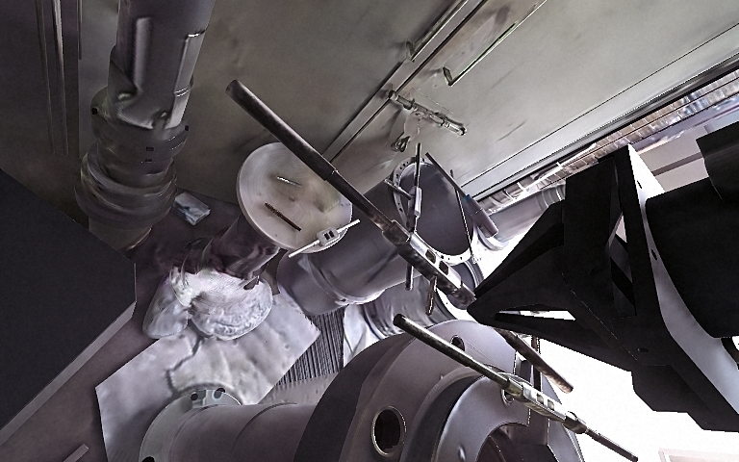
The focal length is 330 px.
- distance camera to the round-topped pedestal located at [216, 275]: 853 mm.
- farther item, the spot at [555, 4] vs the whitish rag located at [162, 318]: The whitish rag located at [162, 318].
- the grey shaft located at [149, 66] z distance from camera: 420 mm.
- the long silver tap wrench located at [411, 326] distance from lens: 207 mm.
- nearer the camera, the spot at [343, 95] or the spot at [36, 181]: The spot at [343, 95].
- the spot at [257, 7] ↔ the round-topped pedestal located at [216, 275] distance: 610 mm.
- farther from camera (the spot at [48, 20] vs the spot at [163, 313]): The spot at [48, 20].
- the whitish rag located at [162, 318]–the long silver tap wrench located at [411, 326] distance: 953 mm.
